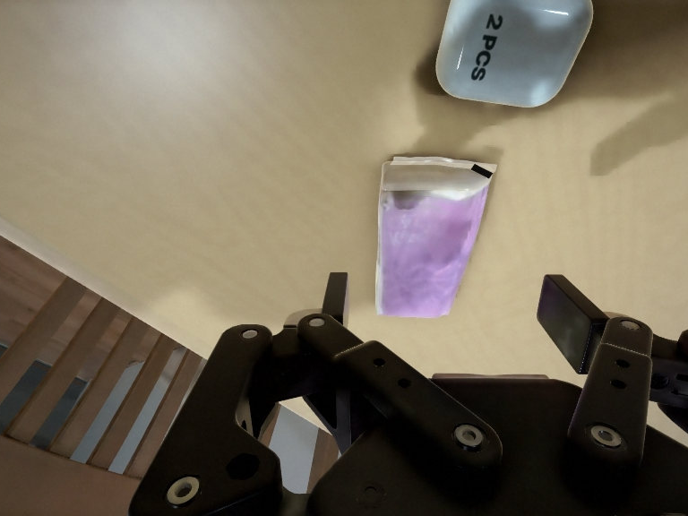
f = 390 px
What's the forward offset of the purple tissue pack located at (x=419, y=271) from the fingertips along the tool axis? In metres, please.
0.055

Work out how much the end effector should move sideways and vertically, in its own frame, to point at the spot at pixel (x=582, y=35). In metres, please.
0.047 right; 0.097 up

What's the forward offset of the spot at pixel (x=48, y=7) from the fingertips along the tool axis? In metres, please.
0.024

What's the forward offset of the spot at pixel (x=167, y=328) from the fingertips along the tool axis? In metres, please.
0.112

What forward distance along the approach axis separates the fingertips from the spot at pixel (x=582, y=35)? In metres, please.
0.007

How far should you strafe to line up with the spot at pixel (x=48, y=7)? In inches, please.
6.2 left

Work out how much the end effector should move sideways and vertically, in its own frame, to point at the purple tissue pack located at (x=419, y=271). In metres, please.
0.002 left; 0.019 down

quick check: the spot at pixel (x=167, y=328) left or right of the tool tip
left

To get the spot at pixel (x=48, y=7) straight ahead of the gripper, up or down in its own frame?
up

